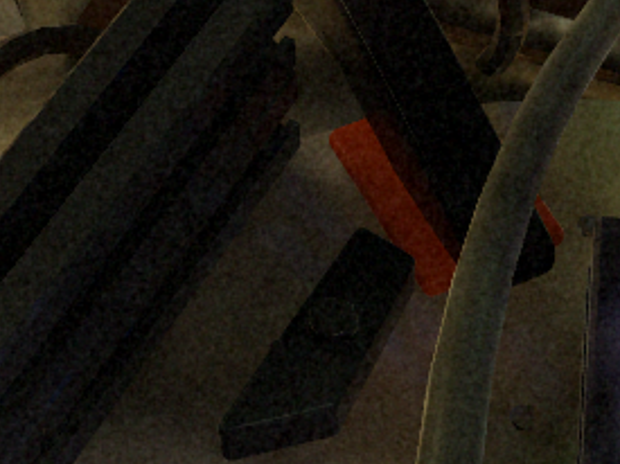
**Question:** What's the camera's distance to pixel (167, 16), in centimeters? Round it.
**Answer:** around 30 cm

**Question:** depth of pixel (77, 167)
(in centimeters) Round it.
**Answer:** around 29 cm

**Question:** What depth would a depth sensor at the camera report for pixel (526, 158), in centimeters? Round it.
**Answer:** around 19 cm

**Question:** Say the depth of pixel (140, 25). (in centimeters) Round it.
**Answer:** around 30 cm

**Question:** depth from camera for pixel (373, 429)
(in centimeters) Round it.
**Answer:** around 30 cm

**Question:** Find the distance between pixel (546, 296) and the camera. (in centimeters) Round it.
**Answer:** around 32 cm

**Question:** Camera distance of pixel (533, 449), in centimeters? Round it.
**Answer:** around 30 cm

